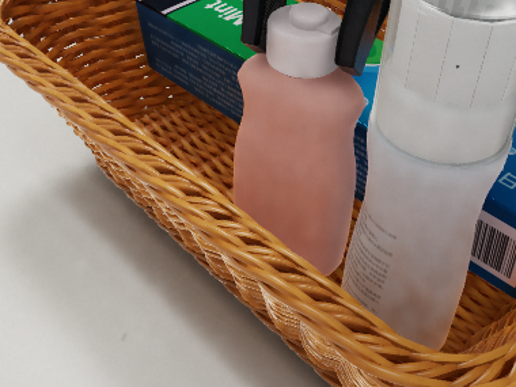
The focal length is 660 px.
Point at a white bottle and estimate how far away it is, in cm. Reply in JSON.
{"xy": [435, 223], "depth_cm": 20.6}
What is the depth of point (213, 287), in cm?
30.5
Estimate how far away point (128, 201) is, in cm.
34.3
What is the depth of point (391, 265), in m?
0.22
